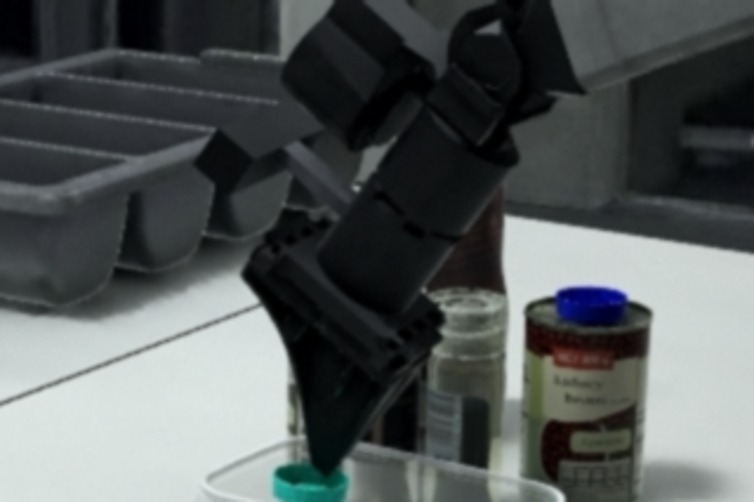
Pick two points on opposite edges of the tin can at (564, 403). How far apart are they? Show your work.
Physical size ≈ 7.2 cm
Endpoints: (521, 402), (645, 406)
Size in pixels = √((645 - 521)² + (406 - 402)²) = 124 px
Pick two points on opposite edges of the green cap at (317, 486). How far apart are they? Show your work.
Physical size ≈ 4.0 cm
Endpoints: (273, 486), (348, 486)
Size in pixels = 348 - 273 = 75 px
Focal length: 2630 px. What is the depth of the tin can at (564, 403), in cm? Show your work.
Depth = focal length · physical size / size in pixels = 2630 · 7.2 / 124 = 152.7 cm
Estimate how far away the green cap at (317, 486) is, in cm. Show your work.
Depth = focal length · physical size / size in pixels = 2630 · 4.0 / 75 = 140.3 cm
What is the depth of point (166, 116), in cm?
222.2
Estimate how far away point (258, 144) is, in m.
1.34
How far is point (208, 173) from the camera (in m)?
1.34
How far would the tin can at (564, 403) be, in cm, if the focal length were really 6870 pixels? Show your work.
Depth = focal length · physical size / size in pixels = 6870 · 7.2 / 124 = 398.9 cm
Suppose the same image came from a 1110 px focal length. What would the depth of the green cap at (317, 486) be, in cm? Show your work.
Depth = focal length · physical size / size in pixels = 1110 · 4.0 / 75 = 59.2 cm
